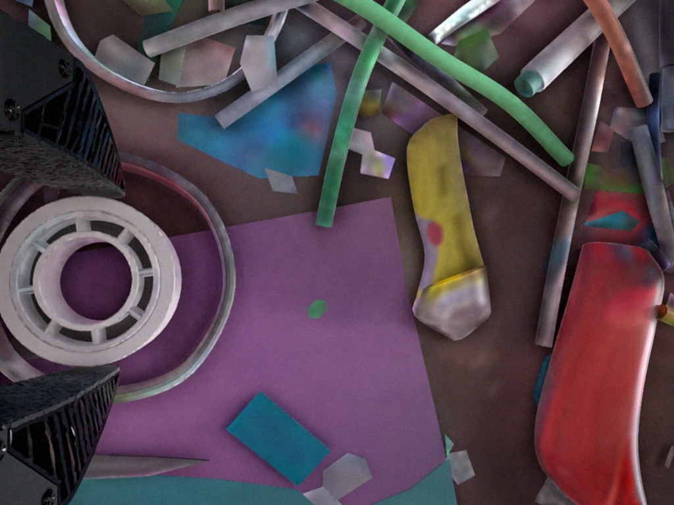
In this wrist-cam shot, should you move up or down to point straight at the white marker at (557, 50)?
up
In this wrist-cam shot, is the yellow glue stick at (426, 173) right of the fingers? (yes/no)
yes
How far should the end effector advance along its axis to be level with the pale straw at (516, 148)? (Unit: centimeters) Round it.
4 cm
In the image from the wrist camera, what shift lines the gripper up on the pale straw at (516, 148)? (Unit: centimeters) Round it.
right 14 cm, up 5 cm
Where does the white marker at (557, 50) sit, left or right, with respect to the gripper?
right
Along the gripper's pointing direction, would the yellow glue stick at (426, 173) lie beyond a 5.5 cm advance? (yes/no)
no
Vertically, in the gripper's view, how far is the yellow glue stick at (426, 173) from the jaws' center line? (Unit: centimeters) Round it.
up 4 cm
